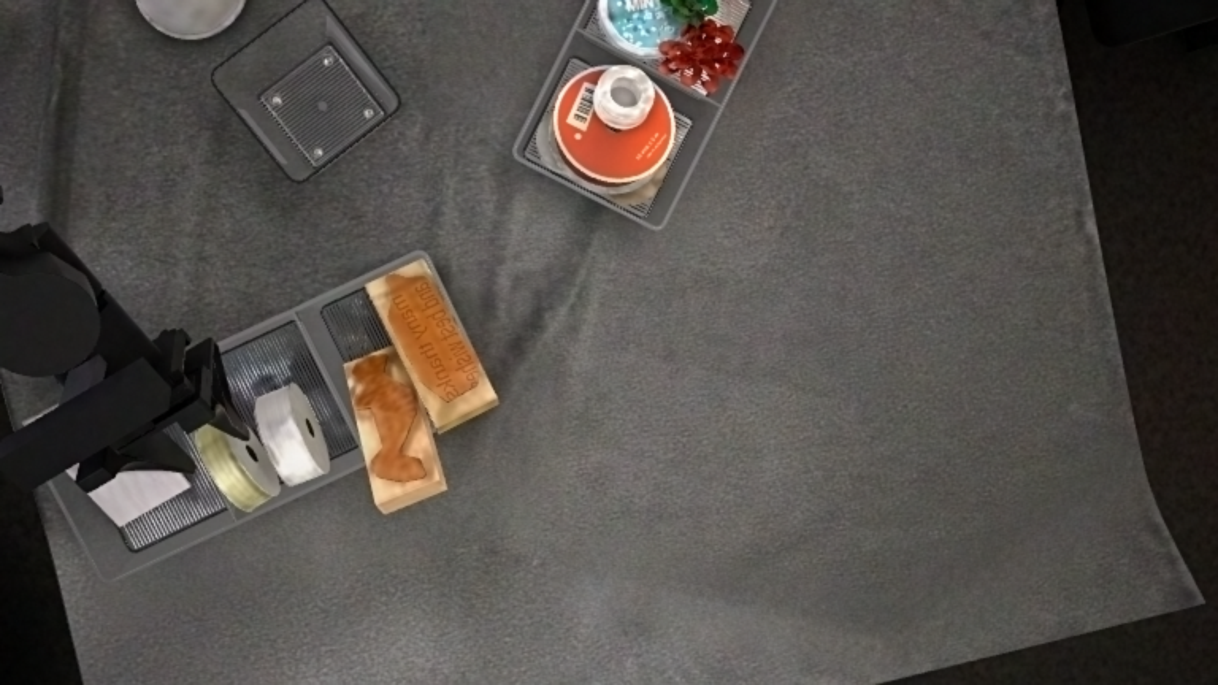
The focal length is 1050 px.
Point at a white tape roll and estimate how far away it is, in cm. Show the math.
Location: (283, 436)
Edges: (274, 391), (309, 480)
Apparent size = √((309 − 274)² + (480 − 391)²) = 96 px
Actual size ≈ 7.3 cm
Depth = focal length × actual size / apparent size = 1050 × 7.3 / 96 = 79.8 cm
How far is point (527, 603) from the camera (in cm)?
89.4
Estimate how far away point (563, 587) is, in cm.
89.7
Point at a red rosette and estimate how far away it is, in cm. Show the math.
Location: (697, 54)
Edges: (685, 85), (715, 20)
Apparent size = √((715 − 685)² + (85 − 20)²) = 72 px
Actual size ≈ 5.4 cm
Depth = focal length × actual size / apparent size = 1050 × 5.4 / 72 = 78.8 cm
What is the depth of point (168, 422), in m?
0.64
